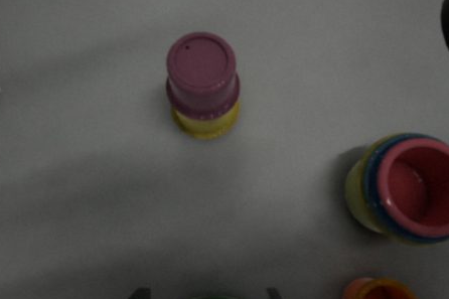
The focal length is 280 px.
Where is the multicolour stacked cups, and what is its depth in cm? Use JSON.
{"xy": [364, 217], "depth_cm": 23.1}
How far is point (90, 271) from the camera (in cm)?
23.9
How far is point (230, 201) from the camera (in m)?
0.252
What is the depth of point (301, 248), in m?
0.245
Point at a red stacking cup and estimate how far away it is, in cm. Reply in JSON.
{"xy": [433, 195], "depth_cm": 22.5}
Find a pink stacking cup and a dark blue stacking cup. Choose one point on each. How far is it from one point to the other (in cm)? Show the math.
Pink stacking cup: pixel (200, 93), depth: about 19.1 cm
Dark blue stacking cup: pixel (413, 236), depth: about 19.2 cm
Offset across the image: about 17.4 cm
Depth offset = 19.2 - 19.1 = 0.1 cm
Straight-line distance = sqrt(offset across the image^2 + depth offset^2) = sqrt(17.4^2 + 0.1^2) = 17.4 cm
